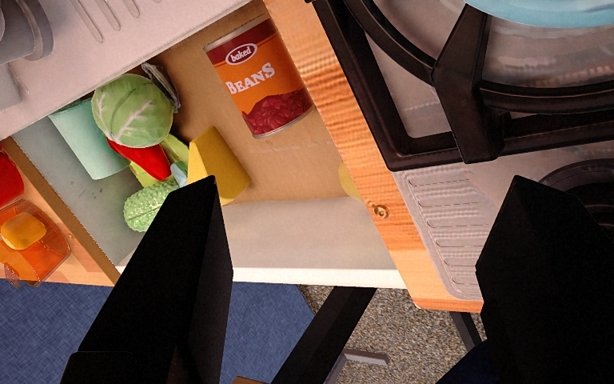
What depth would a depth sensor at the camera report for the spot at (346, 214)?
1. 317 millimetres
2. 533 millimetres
1.
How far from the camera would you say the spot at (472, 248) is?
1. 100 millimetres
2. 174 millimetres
2.
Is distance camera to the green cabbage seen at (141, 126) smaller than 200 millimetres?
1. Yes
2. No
2.
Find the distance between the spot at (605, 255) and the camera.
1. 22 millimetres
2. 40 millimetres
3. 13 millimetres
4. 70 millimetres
4.
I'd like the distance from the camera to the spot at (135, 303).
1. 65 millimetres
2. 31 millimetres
1.
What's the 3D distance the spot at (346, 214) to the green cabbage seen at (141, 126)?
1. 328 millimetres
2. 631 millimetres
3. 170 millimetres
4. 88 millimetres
3.
